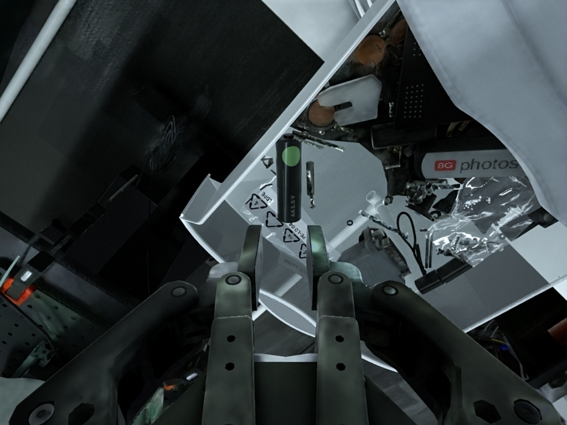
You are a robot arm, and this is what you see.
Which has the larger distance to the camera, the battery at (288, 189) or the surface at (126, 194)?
surface at (126, 194)
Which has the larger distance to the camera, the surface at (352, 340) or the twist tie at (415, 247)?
twist tie at (415, 247)
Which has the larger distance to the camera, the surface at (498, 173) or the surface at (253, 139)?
surface at (253, 139)
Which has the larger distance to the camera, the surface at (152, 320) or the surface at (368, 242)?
surface at (368, 242)
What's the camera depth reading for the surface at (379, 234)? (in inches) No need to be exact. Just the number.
8
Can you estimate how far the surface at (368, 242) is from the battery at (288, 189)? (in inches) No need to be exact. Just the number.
2
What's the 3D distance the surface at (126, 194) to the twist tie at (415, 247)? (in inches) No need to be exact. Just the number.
42
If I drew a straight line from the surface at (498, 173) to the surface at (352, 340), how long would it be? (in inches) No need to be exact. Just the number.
5
